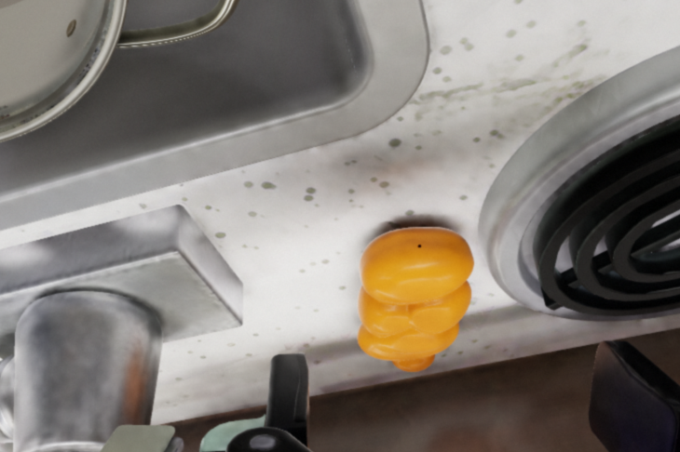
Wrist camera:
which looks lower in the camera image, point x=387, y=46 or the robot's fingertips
the robot's fingertips

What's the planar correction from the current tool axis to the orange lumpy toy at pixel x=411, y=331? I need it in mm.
right by 5 millimeters, down by 23 millimeters

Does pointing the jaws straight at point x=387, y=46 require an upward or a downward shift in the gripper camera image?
up

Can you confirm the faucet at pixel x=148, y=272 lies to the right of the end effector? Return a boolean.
false

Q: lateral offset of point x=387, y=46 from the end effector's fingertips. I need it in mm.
left by 12 millimeters

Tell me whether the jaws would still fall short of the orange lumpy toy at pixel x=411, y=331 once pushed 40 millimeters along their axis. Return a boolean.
true

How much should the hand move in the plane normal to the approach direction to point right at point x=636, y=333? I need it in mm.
right by 116 millimeters, down by 49 millimeters

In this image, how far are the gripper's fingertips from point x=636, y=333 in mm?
190 millimeters

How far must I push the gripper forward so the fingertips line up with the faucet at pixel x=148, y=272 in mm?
62 millimeters

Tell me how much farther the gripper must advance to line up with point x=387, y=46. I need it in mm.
31 millimeters

